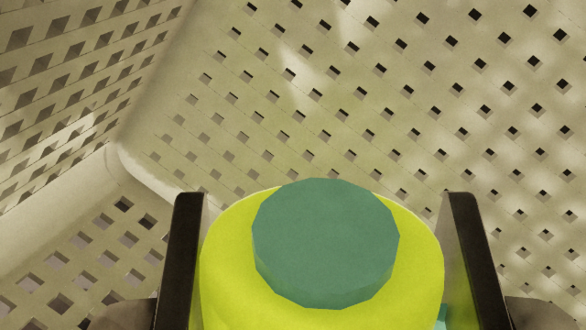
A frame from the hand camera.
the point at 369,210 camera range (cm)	12.2
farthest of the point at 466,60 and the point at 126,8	point at 466,60
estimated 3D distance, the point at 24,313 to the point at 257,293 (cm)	8.0
